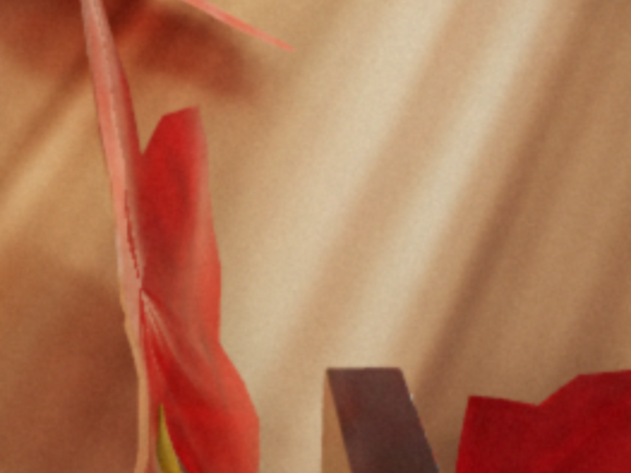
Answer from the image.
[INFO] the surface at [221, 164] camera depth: 40.3 centimetres.
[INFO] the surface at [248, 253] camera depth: 38.7 centimetres.
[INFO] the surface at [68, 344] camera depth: 35.9 centimetres.
